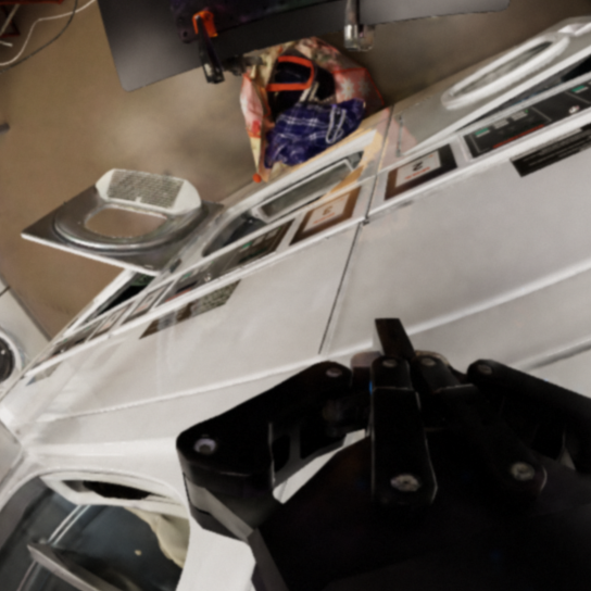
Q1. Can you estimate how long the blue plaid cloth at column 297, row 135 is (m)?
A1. 0.391

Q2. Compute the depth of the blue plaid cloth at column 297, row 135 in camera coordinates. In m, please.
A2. 1.302

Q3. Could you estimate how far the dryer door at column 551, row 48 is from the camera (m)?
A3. 0.612

